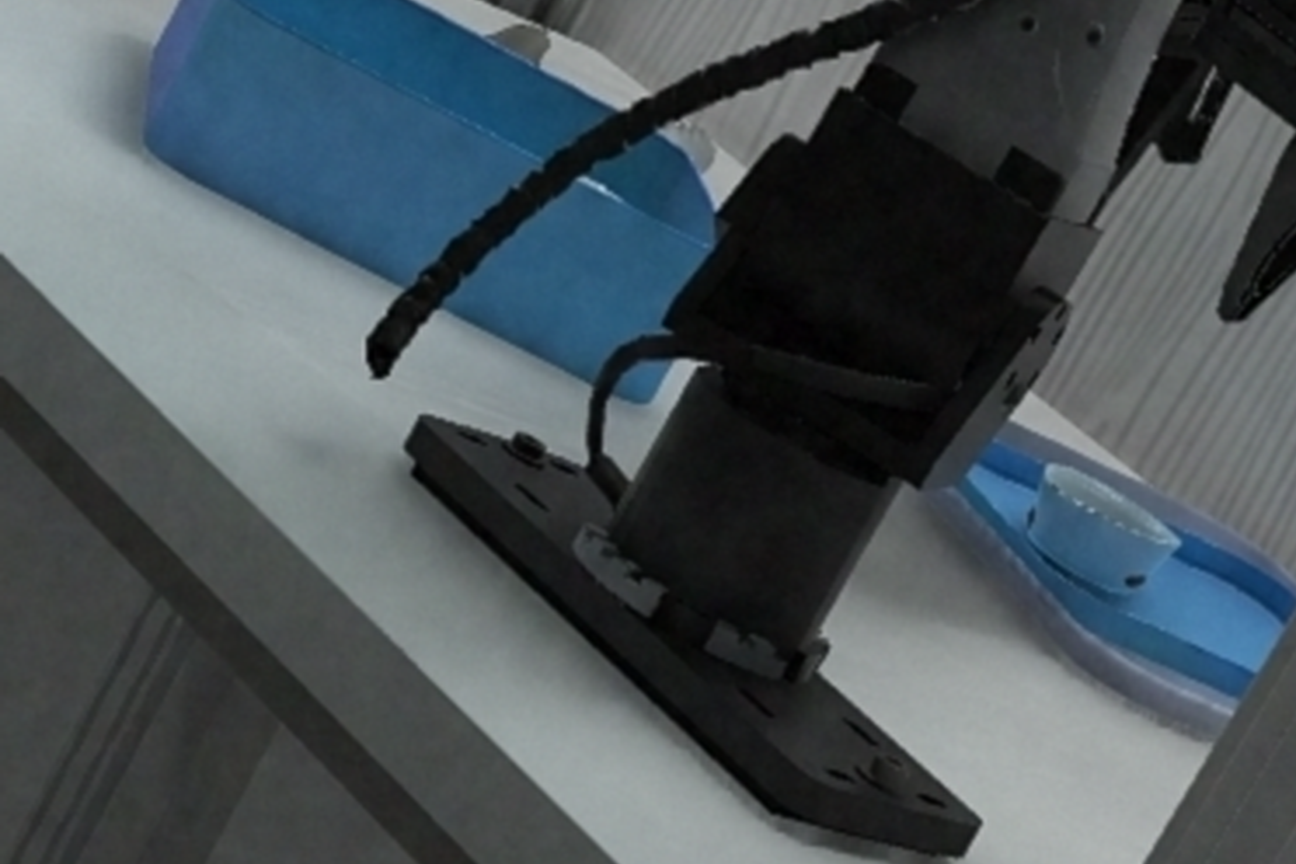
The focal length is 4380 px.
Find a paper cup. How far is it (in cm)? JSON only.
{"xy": [1088, 545], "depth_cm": 154.5}
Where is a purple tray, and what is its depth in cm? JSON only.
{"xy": [1147, 677], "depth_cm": 142.5}
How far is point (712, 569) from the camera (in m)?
1.13
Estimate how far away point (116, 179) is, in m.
1.32
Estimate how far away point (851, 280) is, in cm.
113.1
